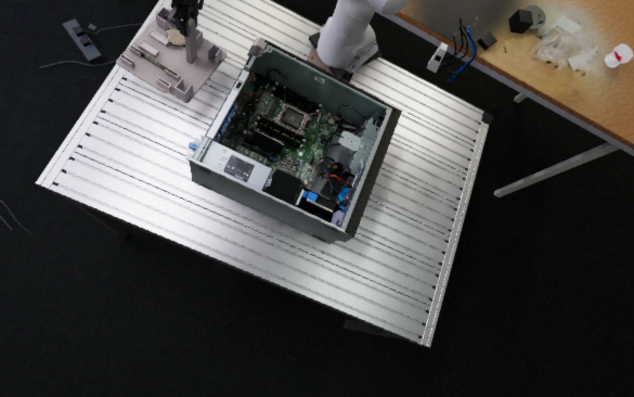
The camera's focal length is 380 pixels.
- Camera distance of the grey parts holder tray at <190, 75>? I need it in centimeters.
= 107.6
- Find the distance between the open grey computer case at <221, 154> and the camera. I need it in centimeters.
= 96.4
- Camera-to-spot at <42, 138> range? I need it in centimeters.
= 176.6
